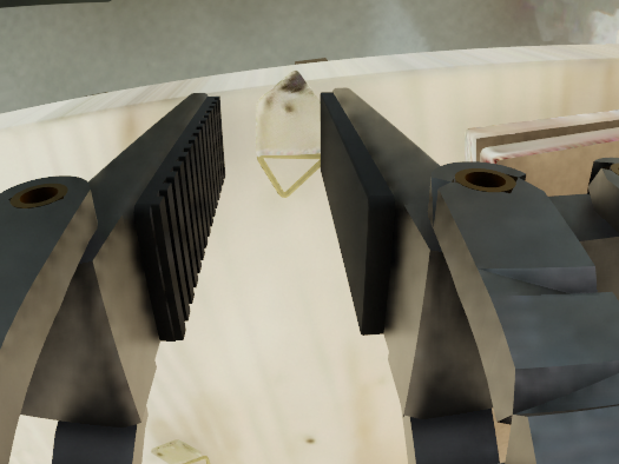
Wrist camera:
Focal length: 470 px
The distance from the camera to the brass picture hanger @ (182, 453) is 0.170 m.
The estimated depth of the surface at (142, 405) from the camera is 0.050 m.
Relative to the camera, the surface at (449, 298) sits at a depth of 0.042 m.
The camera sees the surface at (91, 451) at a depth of 0.045 m.
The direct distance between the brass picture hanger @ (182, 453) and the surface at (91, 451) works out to 0.143 m.
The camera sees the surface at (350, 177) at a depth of 0.065 m.
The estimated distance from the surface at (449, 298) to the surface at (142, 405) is 0.036 m.
